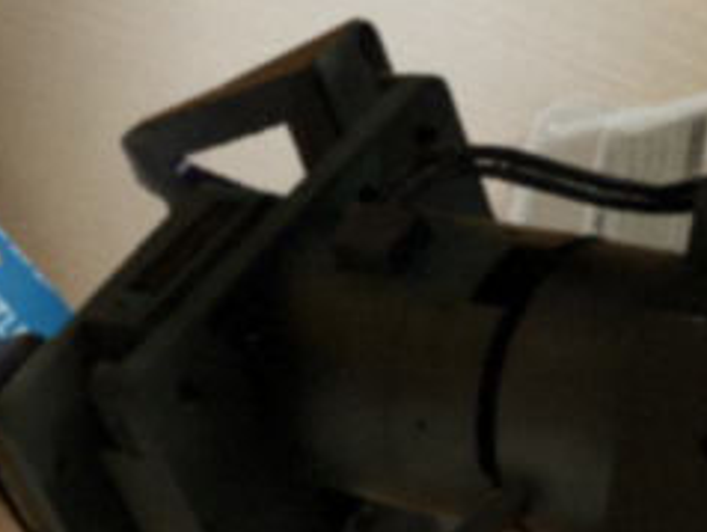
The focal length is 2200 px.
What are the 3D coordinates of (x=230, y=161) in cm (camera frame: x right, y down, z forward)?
(-3.6, -3.1, 64.5)

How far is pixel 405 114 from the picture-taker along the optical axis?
44.3 centimetres

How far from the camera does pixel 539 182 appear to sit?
1.332 feet

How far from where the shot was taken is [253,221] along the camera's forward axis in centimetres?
42.6

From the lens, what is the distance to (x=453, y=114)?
45.6 cm

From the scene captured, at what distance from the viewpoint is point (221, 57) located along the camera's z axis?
648mm

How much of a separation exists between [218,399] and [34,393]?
0.034 metres

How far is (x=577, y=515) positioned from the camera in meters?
0.379

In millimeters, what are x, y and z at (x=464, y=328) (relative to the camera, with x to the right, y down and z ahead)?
(19, 11, 387)

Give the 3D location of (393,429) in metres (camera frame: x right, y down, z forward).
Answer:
(0.007, 0.029, 0.397)

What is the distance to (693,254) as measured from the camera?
0.381 m

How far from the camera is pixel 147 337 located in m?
0.407

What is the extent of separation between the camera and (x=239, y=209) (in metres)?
0.425
